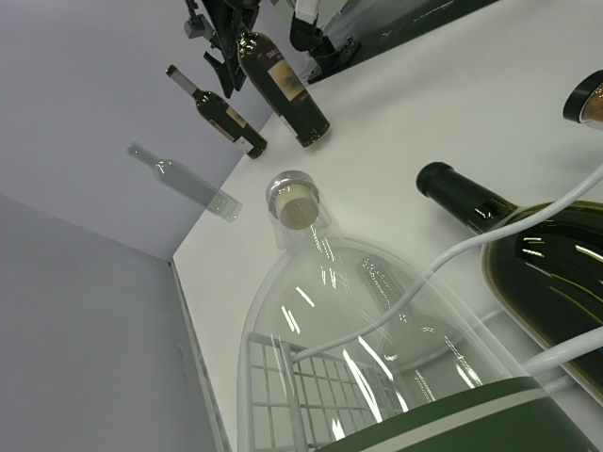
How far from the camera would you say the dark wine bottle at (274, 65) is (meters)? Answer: ~0.407m
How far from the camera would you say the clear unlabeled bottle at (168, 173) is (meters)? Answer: ~0.490m
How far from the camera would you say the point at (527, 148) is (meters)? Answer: ~0.210m
